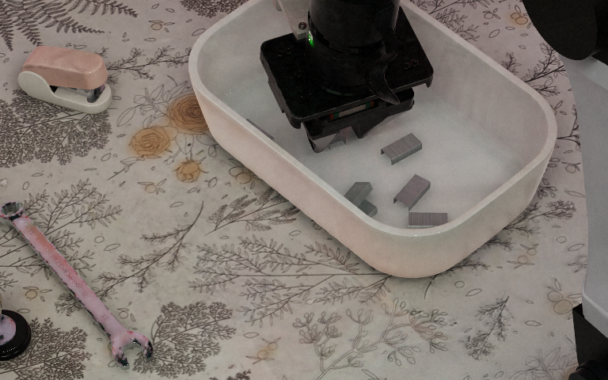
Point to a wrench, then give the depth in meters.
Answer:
(105, 319), 1.348 meters

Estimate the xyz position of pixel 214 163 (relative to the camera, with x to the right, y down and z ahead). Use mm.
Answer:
(-63, -19, 1444)

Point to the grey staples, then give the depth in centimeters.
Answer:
(411,188), 141.3 centimeters

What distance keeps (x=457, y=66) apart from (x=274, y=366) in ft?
0.859

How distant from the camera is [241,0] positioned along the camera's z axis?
5.089 feet

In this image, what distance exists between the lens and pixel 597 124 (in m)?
1.063

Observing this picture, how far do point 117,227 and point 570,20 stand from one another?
494 millimetres

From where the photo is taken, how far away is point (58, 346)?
1343 millimetres

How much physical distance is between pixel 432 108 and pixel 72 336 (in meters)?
0.312

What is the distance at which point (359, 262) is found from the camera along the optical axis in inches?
54.48

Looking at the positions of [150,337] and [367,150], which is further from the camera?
[367,150]

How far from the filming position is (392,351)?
1335 mm

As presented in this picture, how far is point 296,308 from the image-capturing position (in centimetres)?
136.0

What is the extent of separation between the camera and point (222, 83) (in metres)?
1.472

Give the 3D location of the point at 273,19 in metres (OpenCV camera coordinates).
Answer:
(-0.022, -0.123, 1.480)

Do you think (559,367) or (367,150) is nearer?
(559,367)

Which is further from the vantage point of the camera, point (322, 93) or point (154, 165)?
point (154, 165)

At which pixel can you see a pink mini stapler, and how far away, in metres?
(86, 70), 1.450 metres

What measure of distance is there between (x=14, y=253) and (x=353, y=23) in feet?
0.961

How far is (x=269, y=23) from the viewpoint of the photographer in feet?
4.854
